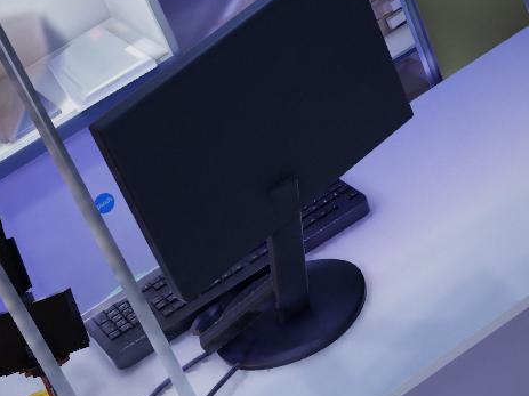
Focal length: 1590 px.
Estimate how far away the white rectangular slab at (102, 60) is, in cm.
379.6
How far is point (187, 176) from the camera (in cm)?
207.8
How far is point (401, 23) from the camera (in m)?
4.096
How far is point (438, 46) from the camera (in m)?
3.200
